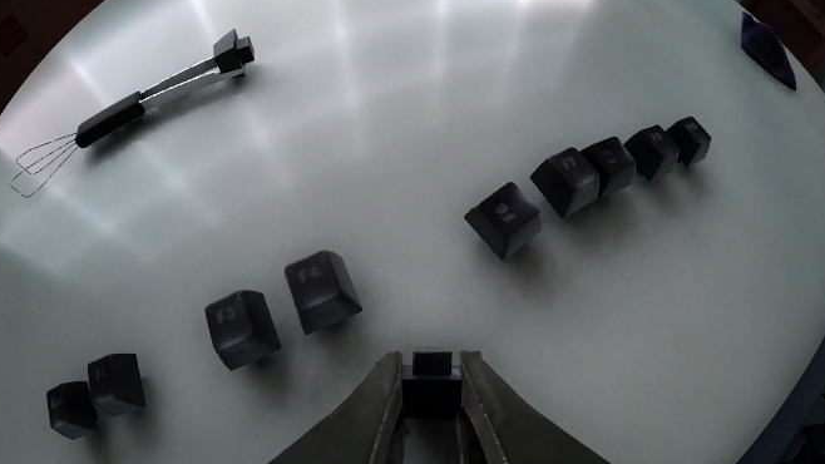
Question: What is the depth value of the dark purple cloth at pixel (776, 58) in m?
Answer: 0.158

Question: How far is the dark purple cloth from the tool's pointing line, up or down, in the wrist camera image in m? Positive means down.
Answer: -0.141

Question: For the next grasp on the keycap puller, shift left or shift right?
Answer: left

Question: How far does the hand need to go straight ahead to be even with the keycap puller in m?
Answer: 0.067

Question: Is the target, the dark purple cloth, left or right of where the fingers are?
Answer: right

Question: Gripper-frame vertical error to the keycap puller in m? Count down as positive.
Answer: -0.074

